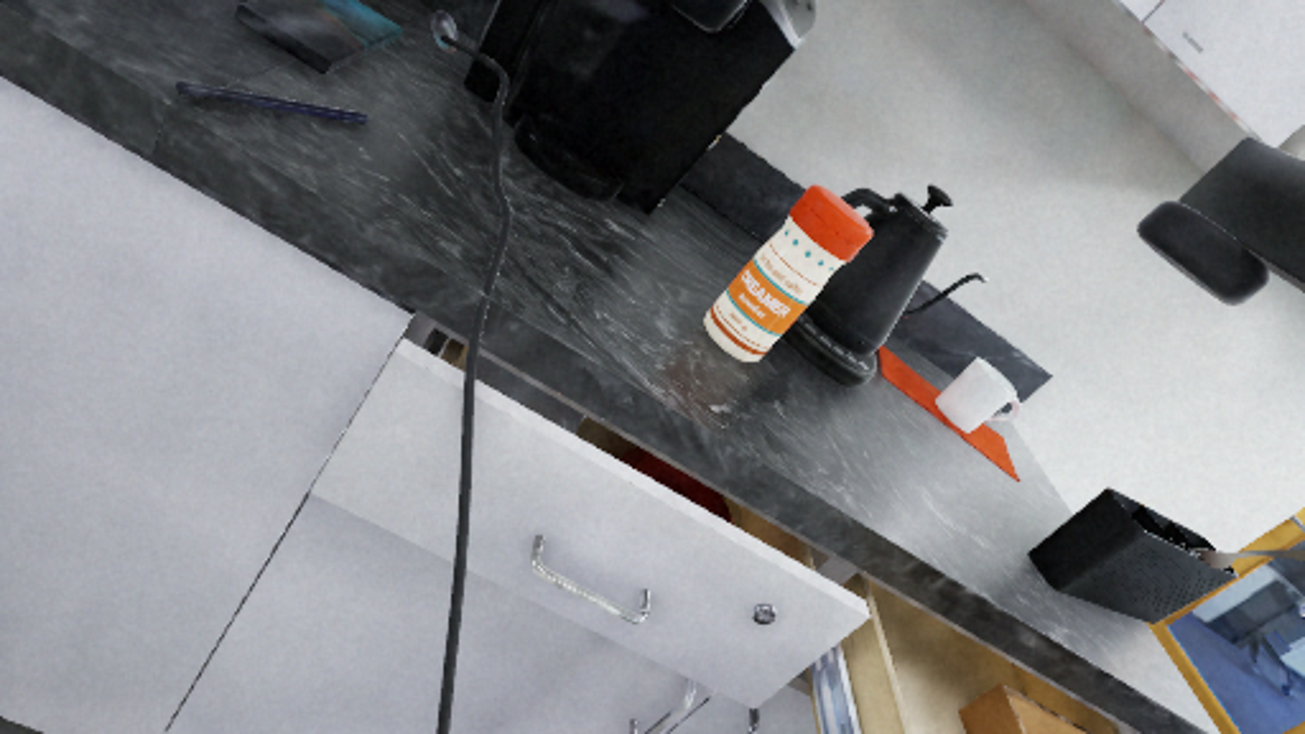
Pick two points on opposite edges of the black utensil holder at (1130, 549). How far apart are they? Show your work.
Physical size ≈ 12.3 cm
Edges: (1110, 608), (1159, 512)
Size in pixels = sqrt((1159 - 1110)^2 + (608 - 512)^2) = 108 px
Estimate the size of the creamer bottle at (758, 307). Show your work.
Physical size ≈ 13.2 cm
Edges: (723, 349), (813, 242)
Size in pixels = sqrt((813 - 723)^2 + (349 - 242)^2) = 140 px
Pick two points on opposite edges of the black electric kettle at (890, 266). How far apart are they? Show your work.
Physical size ≈ 15.9 cm
Edges: (833, 338), (923, 226)
Size in pixels = sqrt((923 - 833)^2 + (338 - 226)^2) = 144 px
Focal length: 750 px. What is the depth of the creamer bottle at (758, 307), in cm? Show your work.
Distance from the camera = focal length * physical size / size in pixels = 750 * 13.2 / 140 = 70.7 cm
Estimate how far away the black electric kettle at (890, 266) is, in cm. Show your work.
Distance from the camera = focal length * physical size / size in pixels = 750 * 15.9 / 144 = 82.8 cm
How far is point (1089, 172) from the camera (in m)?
1.09
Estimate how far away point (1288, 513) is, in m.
1.40
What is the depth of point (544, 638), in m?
0.73
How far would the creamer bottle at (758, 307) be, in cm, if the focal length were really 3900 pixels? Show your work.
Distance from the camera = focal length * physical size / size in pixels = 3900 * 13.2 / 140 = 367.7 cm
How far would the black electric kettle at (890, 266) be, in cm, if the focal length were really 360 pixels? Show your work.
Distance from the camera = focal length * physical size / size in pixels = 360 * 15.9 / 144 = 39.8 cm
